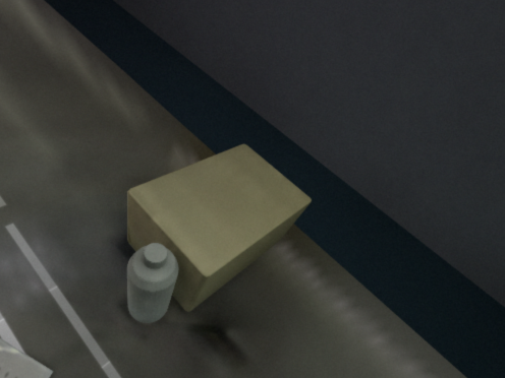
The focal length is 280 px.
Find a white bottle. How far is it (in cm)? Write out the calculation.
Location: (158, 286)
Opposite edges: (127, 284), (175, 284)
Size in the image = 175 - 127 = 48 px
Real size ≈ 6.8 cm
Distance from the camera = focal length · real size / size in the image = 280 · 6.8 / 48 = 39.7 cm
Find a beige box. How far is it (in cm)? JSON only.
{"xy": [204, 236], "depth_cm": 44.4}
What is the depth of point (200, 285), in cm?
42.9
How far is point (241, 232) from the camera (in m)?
0.469
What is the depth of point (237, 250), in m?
0.444
